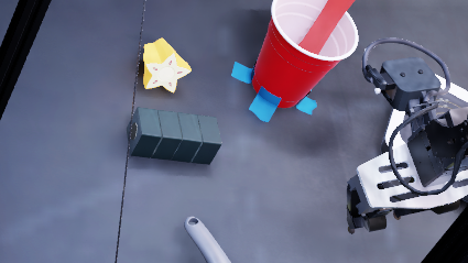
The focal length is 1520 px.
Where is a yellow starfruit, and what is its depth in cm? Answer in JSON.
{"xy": [166, 65], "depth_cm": 159.9}
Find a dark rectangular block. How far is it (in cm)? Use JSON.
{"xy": [174, 129], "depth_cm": 155.1}
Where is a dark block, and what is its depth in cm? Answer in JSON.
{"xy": [206, 132], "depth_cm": 156.8}
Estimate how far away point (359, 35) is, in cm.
182.1
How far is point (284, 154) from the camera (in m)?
1.652
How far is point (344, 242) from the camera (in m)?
1.616
